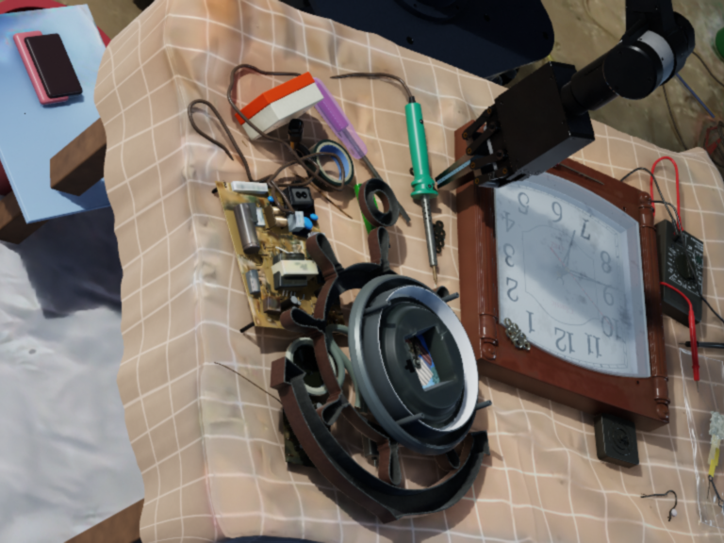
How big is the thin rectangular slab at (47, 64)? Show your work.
Physical size ≈ 10.0 cm
Endpoints: (33, 31), (63, 101)
Size in pixels = √((63 - 33)² + (101 - 31)²) = 76 px
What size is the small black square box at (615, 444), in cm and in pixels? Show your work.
Physical size ≈ 5.9 cm
Endpoints: (613, 415), (618, 465)
Size in pixels = √((618 - 613)² + (465 - 415)²) = 50 px
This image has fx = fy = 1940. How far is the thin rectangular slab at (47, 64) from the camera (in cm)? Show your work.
Depth = focal length · physical size / size in pixels = 1940 · 10.0 / 76 = 255.3 cm
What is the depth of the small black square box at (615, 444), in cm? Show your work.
Depth = focal length · physical size / size in pixels = 1940 · 5.9 / 50 = 228.9 cm
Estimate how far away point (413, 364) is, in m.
2.05
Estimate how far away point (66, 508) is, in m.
2.44
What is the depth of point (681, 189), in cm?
258.2
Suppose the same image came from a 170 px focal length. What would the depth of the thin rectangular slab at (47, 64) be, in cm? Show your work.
Depth = focal length · physical size / size in pixels = 170 · 10.0 / 76 = 22.4 cm
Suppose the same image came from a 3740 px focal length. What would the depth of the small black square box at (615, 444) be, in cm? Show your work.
Depth = focal length · physical size / size in pixels = 3740 · 5.9 / 50 = 441.3 cm
